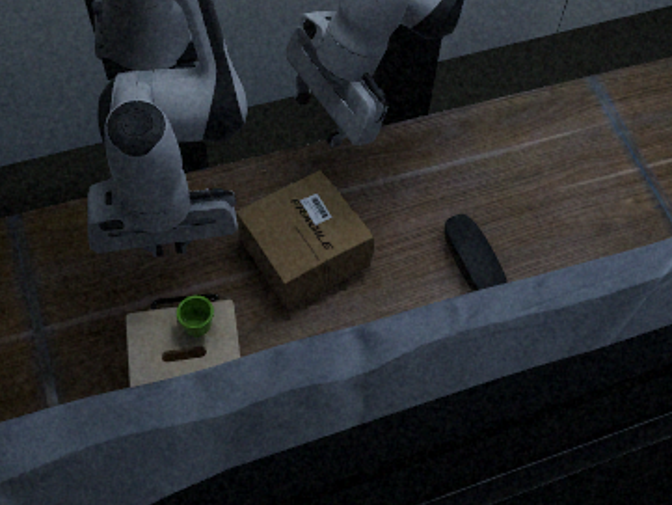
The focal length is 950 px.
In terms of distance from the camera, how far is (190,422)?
1.766 ft

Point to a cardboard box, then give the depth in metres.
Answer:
(285, 228), 1.459 metres

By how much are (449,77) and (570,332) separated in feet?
7.63

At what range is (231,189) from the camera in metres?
1.60

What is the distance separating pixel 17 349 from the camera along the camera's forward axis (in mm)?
1442

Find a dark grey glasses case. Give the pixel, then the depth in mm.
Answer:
[479,256], 1502 mm

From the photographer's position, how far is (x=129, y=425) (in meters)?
0.53

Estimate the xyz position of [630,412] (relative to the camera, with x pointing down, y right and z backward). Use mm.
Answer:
(121, 223, -712)

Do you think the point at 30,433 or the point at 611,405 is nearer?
the point at 30,433

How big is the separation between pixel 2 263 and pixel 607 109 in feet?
3.52

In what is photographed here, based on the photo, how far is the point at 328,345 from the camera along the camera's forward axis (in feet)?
1.67

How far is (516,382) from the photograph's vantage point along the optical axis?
0.55m

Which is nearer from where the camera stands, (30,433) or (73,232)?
(30,433)

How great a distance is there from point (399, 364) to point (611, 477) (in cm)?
41.7

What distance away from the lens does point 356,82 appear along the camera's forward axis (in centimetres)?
132.9

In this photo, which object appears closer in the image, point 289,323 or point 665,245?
point 665,245

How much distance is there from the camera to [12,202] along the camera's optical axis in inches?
102.04

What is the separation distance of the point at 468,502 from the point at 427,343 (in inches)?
3.72

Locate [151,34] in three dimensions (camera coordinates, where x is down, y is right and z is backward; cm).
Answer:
(-37.7, -31.6, -165.3)
